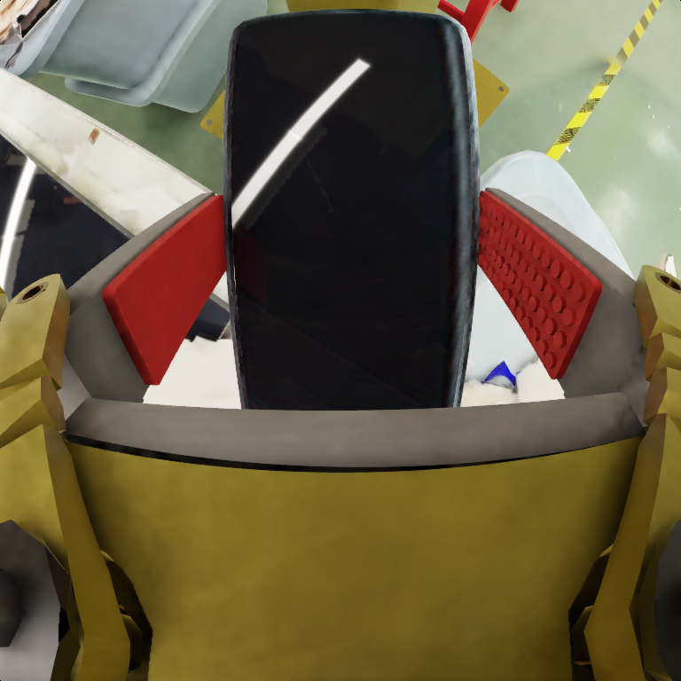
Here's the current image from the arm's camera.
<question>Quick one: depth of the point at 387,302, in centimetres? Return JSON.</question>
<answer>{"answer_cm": 9.3}</answer>
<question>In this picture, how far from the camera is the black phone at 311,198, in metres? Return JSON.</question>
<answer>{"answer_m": 0.085}</answer>
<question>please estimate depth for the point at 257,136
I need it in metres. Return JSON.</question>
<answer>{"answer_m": 0.080}</answer>
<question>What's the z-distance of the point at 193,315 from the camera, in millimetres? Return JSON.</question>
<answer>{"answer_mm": 72}</answer>
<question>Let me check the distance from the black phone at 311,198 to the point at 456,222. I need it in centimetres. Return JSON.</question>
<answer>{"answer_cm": 4.1}</answer>
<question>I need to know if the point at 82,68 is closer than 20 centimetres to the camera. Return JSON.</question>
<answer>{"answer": false}</answer>
